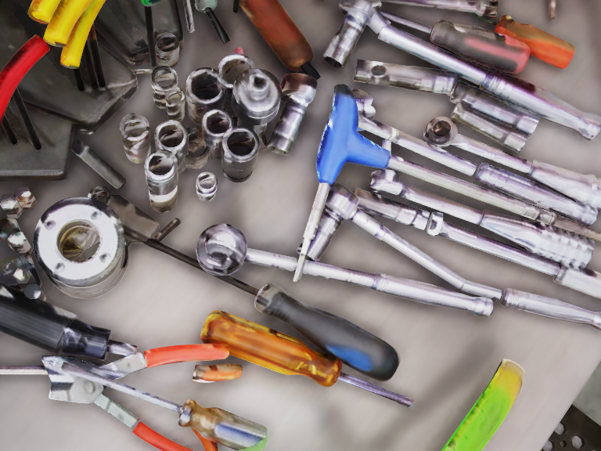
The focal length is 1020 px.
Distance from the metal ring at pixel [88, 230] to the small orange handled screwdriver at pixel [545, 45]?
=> approx. 43.0 cm
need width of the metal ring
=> approx. 6.8 cm
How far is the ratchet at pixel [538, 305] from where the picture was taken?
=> approx. 84.3 cm
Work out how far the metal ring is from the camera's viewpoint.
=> approx. 81.8 cm
